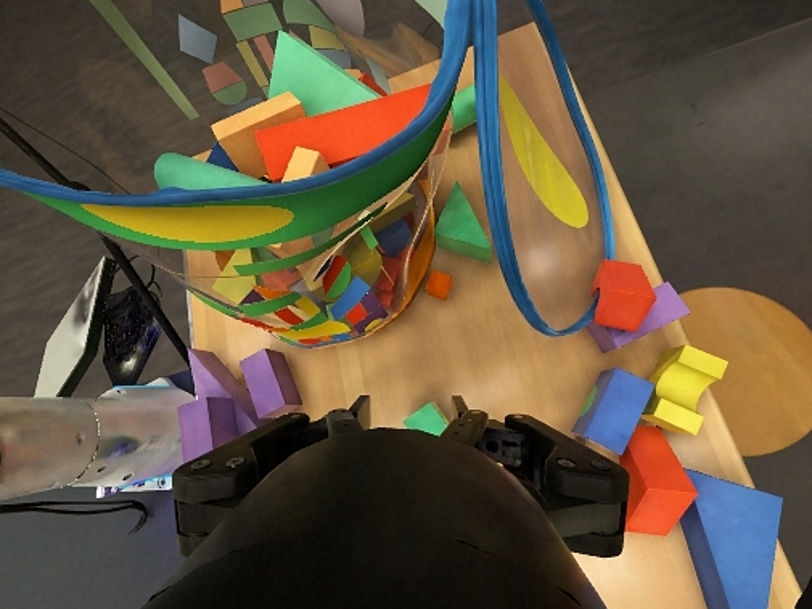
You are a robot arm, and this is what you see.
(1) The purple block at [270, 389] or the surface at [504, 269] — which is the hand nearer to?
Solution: surface at [504, 269]
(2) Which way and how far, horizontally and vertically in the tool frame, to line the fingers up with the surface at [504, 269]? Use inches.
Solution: 2.3 to the right; 3.5 up
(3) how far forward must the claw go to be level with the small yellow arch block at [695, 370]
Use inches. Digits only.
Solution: 3.7
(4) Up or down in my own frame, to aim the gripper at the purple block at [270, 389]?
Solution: down
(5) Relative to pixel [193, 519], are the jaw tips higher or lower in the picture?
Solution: higher
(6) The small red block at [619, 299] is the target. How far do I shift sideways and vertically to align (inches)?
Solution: 7.3 to the right; 2.9 up
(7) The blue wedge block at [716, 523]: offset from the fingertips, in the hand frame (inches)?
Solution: 10.3 to the right; 4.6 down; 2.3 forward
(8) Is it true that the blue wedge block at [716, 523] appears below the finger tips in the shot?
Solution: yes
